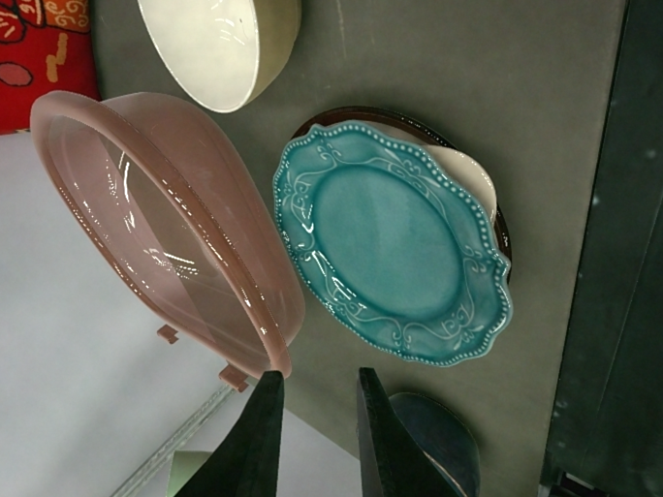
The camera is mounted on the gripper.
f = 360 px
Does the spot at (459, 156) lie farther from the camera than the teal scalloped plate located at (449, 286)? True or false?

False

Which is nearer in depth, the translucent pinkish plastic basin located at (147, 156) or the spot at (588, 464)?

The translucent pinkish plastic basin located at (147, 156)

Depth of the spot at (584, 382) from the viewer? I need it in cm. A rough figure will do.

28 centimetres

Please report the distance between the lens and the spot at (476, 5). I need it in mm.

187 millimetres

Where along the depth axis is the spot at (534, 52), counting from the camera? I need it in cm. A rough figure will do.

18 centimetres

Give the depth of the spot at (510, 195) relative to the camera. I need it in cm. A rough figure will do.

23 centimetres

